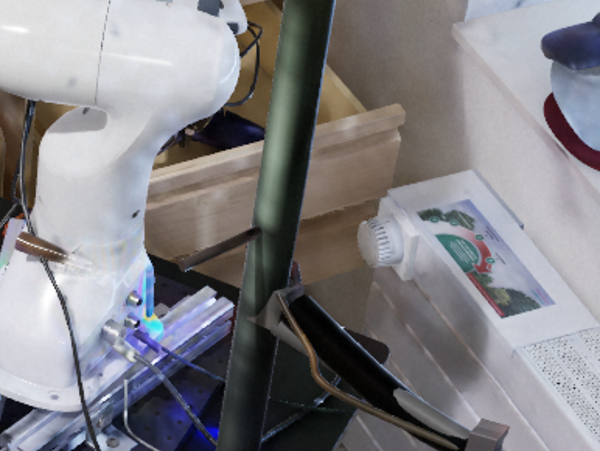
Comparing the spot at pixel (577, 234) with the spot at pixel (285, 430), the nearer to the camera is the spot at pixel (285, 430).
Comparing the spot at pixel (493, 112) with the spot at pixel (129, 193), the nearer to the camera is the spot at pixel (129, 193).
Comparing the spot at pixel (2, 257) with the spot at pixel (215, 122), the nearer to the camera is the spot at pixel (2, 257).
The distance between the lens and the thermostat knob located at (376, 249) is 3.14 m.
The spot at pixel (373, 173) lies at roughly 3.24 m from the camera.
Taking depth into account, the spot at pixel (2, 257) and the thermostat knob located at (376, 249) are 0.59 m apart.
